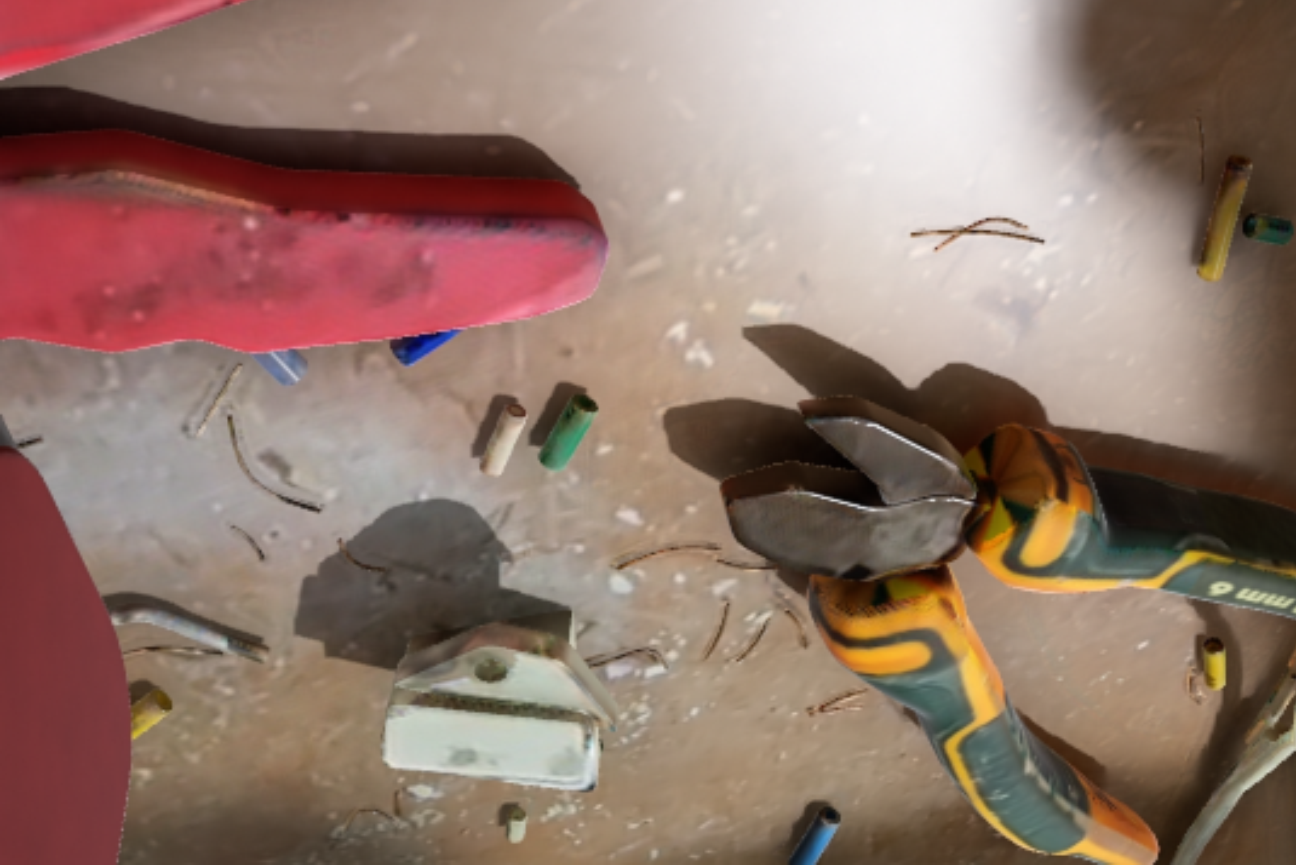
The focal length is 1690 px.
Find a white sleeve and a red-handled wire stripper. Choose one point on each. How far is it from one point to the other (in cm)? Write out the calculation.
White sleeve: at (492, 454), depth ≈ 25.1 cm
Red-handled wire stripper: at (180, 212), depth ≈ 20.1 cm
Offset across the image ≈ 4.2 cm
Depth offset = 25.1 - 20.1 = 5.0 cm
Total distance = √(offset across the image² + depth offset²) = √(4.2² + 5.0²) = 6.5 cm
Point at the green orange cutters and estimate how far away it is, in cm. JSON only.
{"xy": [1013, 500], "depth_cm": 26.9}
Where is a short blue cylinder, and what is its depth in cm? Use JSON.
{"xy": [822, 822], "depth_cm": 33.8}
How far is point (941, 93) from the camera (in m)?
0.237
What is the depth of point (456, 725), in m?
0.257
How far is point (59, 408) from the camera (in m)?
0.228
